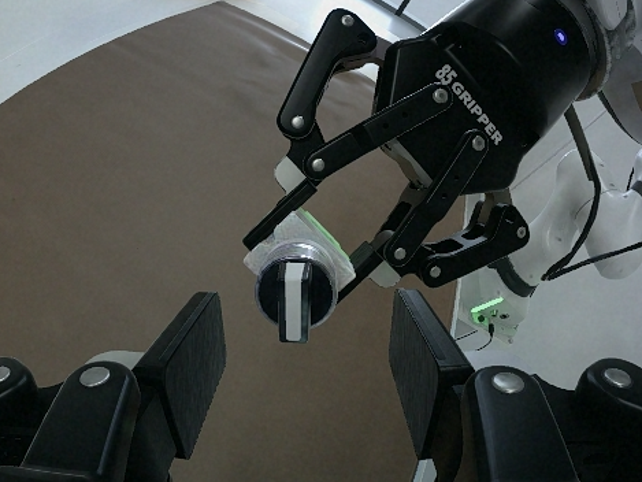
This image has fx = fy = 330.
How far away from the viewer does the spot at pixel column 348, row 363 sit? about 0.380 meters
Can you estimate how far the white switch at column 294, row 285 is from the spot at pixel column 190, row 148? about 0.417 meters
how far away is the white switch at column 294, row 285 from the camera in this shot about 0.093 meters
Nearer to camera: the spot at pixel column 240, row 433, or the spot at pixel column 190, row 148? the spot at pixel column 240, row 433
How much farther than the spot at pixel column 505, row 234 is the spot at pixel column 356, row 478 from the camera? about 0.173 meters
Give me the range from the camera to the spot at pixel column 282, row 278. about 0.093 meters
